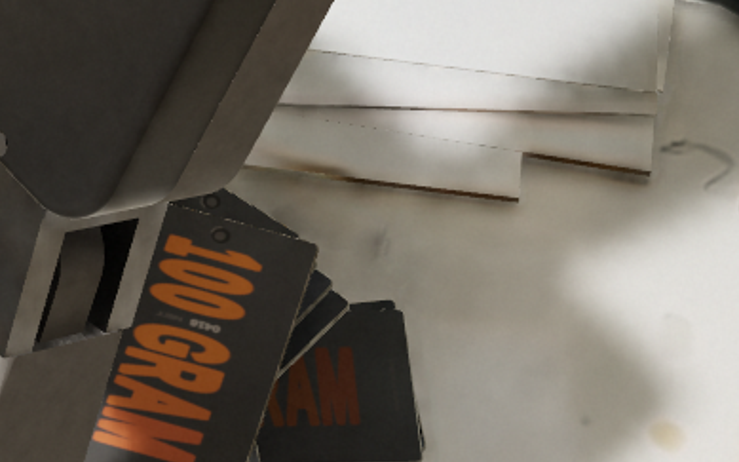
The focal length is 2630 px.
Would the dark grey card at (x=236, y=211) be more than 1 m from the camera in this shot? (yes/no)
No

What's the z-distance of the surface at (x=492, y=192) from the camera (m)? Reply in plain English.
The range from the camera to the surface at (x=492, y=192) is 0.755 m.

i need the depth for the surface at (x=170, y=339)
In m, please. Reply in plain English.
The surface at (x=170, y=339) has a depth from the camera of 0.652 m.

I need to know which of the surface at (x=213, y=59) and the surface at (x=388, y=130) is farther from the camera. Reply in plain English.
Comparing how far the surface at (x=213, y=59) and the surface at (x=388, y=130) are from the camera, the farther is the surface at (x=388, y=130).

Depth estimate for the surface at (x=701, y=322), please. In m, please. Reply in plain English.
The depth at the surface at (x=701, y=322) is 0.736 m.

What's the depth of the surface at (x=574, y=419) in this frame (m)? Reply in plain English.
The surface at (x=574, y=419) has a depth from the camera of 0.714 m.

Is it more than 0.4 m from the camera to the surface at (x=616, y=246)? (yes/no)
Yes

